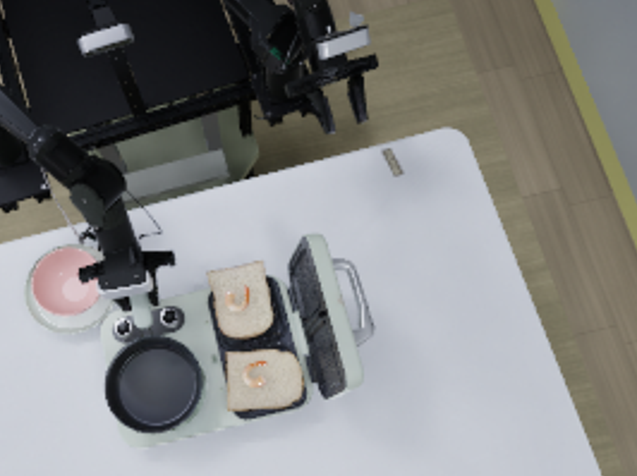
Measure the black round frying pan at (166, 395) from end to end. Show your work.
Physical size ~ 16.3 cm
Endpoints: (131, 428), (175, 339)
Size in pixels = sqrt((175 - 131)**2 + (428 - 339)**2) = 99 px
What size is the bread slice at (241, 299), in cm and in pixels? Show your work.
Physical size ~ 13.2 cm
Endpoints: (234, 266), (249, 336)
Size in pixels = sqrt((249 - 234)**2 + (336 - 266)**2) = 72 px
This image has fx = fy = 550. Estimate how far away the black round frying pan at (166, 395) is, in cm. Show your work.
Distance from the camera = focal length * physical size / size in pixels = 550 * 16.3 / 99 = 90.6 cm
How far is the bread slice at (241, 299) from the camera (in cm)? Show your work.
Distance from the camera = focal length * physical size / size in pixels = 550 * 13.2 / 72 = 100.8 cm
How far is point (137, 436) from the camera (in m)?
0.961
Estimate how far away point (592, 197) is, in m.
1.897
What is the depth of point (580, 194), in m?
1.900
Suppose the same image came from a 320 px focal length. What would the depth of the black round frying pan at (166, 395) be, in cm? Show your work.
Distance from the camera = focal length * physical size / size in pixels = 320 * 16.3 / 99 = 52.7 cm
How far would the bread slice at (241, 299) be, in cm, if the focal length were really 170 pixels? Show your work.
Distance from the camera = focal length * physical size / size in pixels = 170 * 13.2 / 72 = 31.2 cm
